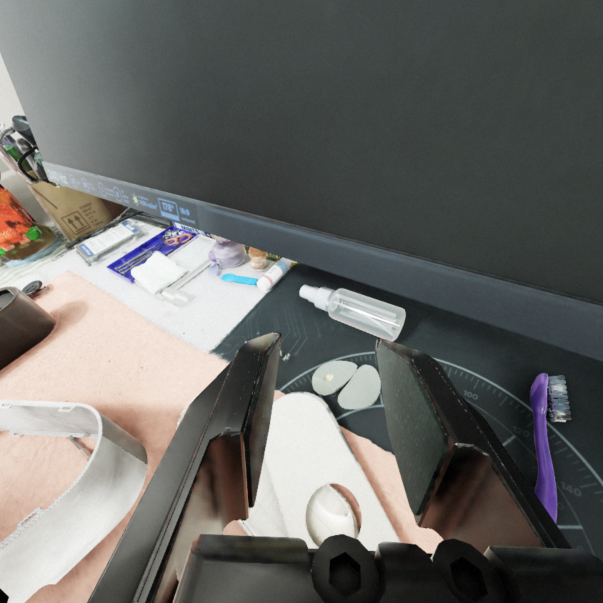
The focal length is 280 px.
When the clear spray bottle at pixel (359, 316) and the purple toothbrush at pixel (546, 494) are compared by camera distance, the farther is the clear spray bottle.
The depth at the spot at pixel (311, 146) is thirteen centimetres.
Measured from the camera, the spot at pixel (205, 555) is two centimetres away.
The depth of the spot at pixel (262, 290) is thirty-five centimetres.
The spot at pixel (103, 146) has a depth from the camera of twenty-four centimetres.
The spot at pixel (589, 86) appears at a camera distance of eight centimetres.
The camera sees the spot at pixel (601, 168) at a depth of eight centimetres.
The distance from the camera to the spot at pixel (427, 58) is nine centimetres.
